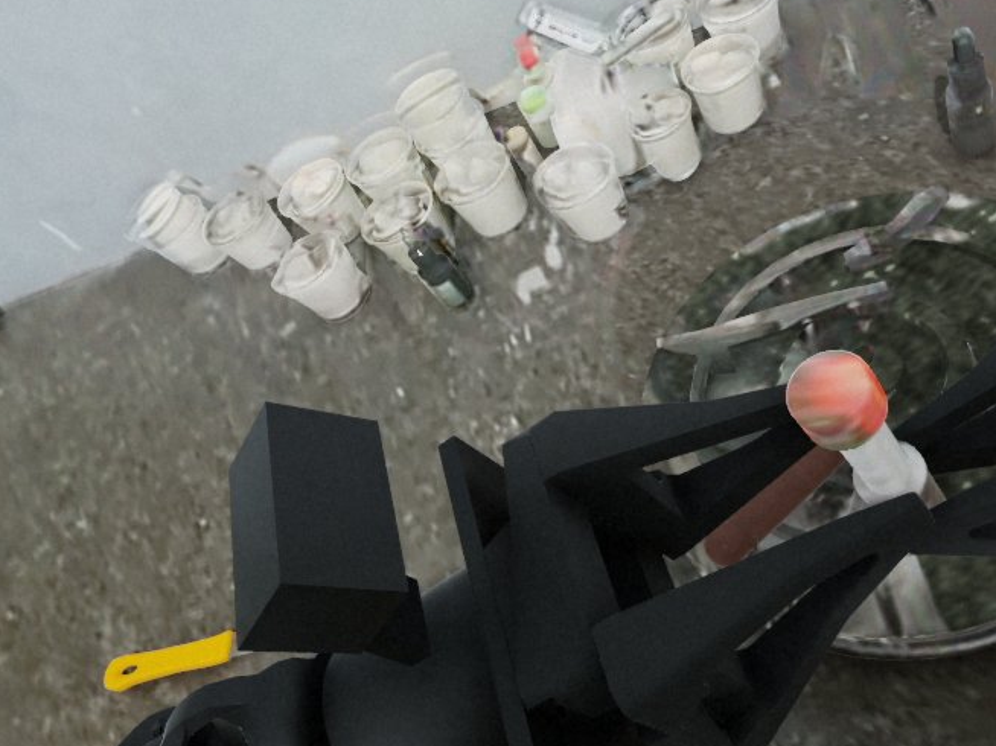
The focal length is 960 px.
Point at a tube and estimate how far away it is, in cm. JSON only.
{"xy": [815, 401], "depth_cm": 21.2}
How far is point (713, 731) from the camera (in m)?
0.226
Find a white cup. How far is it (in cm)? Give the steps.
Pixel: (733, 66)
Edge pixels: (717, 35), (726, 133)
Span in pixels = sqrt((726 - 717)^2 + (133 - 35)^2) = 98 px
Physical span ≈ 6.7 cm
Depth = focal length * physical span / span in pixels = 960 * 6.7 / 98 = 65.6 cm
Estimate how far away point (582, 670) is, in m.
0.208
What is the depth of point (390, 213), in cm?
69.8
